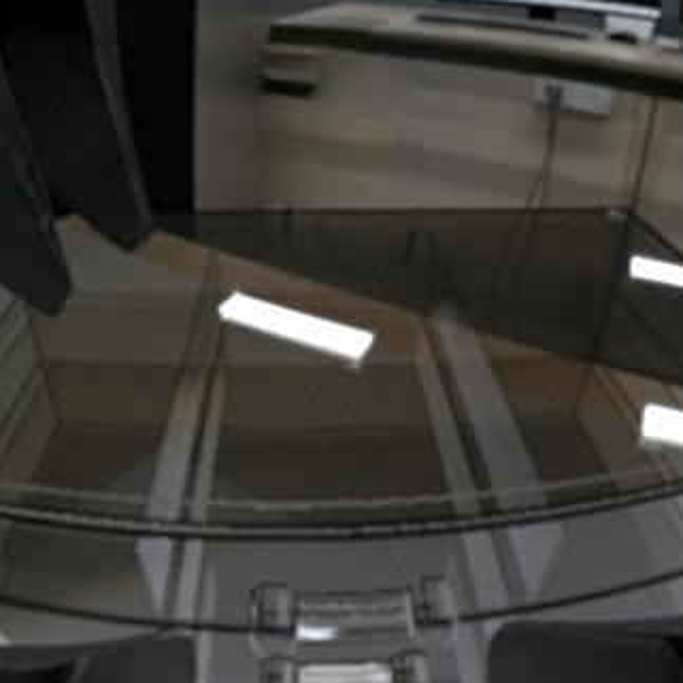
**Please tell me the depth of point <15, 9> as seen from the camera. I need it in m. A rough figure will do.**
0.13

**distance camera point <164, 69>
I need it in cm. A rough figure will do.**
92

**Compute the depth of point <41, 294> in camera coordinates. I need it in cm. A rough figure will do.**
13

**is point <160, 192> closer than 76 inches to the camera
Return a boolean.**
True

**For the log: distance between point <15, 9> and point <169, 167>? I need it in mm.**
952

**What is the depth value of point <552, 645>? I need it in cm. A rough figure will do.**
8

